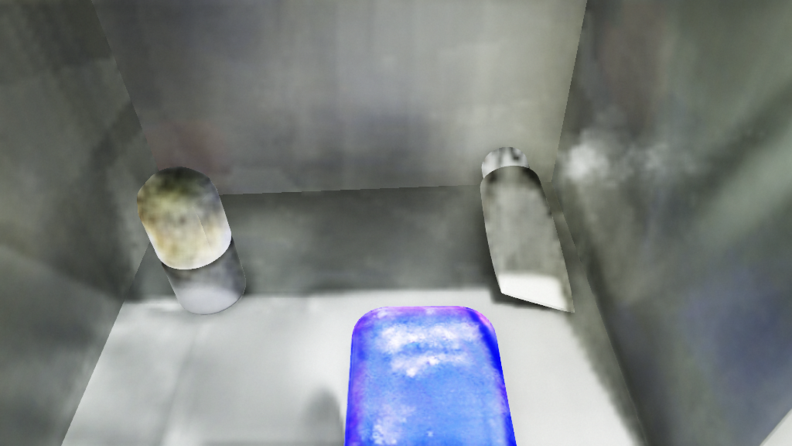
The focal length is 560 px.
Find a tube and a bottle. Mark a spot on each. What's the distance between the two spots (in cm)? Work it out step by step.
Tube: pixel (517, 267), depth ~ 26.3 cm
Bottle: pixel (187, 204), depth ~ 23.1 cm
Difference across the image ~ 14.6 cm
Depth difference = 26.3 - 23.1 = 3.2 cm
Total distance = sqrt(difference across the image**2 + depth difference**2) = sqrt(14.6**2 + 3.2**2) = 14.9 cm
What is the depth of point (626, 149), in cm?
22.8
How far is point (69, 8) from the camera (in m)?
0.24
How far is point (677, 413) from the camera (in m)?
0.19
